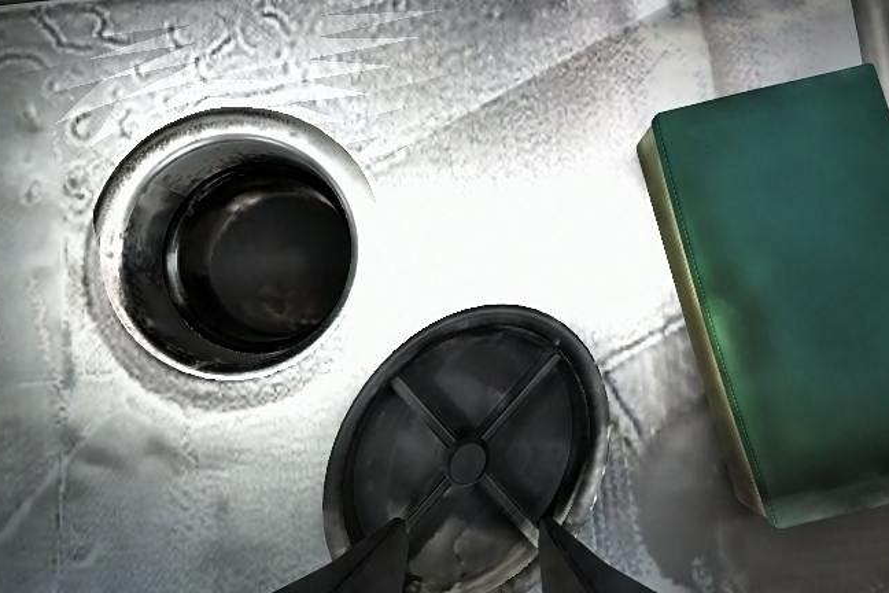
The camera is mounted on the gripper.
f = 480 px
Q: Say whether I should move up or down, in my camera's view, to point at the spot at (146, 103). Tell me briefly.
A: Should be up.
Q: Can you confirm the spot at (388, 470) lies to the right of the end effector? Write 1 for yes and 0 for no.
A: 0
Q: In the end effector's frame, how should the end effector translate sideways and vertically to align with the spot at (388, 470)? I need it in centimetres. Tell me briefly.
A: Go 2.9 centimetres left and 1.8 centimetres down.
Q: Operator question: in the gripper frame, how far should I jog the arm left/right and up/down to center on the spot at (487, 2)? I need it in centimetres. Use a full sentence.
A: It's 0.4 centimetres right and 12.0 centimetres up in the gripper's frame.
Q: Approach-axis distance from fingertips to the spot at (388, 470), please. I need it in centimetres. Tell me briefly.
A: About 3.5 centimetres, forward only.
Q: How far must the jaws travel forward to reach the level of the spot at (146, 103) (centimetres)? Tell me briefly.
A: Close to 12.4 centimetres.
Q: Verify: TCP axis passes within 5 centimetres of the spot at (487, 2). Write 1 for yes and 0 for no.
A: 0
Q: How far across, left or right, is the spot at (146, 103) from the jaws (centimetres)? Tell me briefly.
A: Best guess: 13.0 centimetres left.
